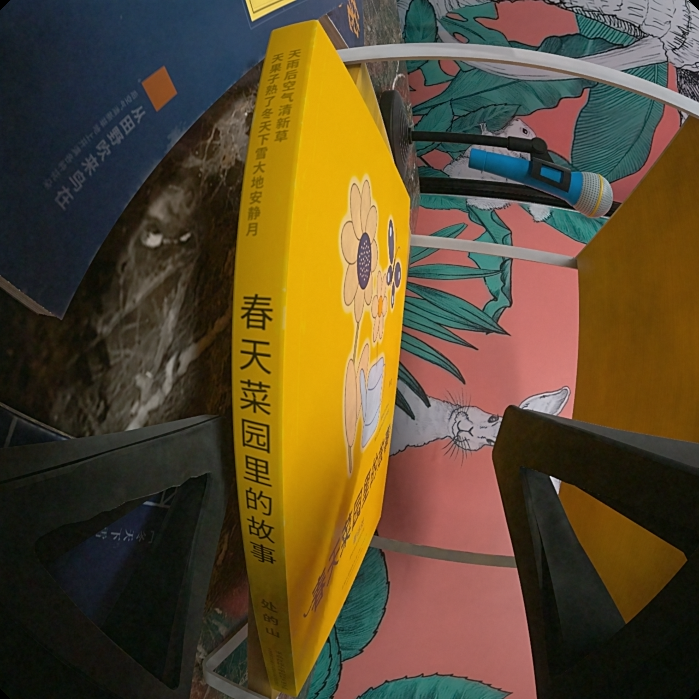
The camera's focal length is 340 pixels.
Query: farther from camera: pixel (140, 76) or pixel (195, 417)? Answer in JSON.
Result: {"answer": "pixel (195, 417)"}
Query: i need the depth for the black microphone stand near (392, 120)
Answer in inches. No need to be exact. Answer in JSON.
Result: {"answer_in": 11}
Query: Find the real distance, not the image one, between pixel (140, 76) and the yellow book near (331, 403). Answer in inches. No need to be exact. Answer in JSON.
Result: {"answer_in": 3}
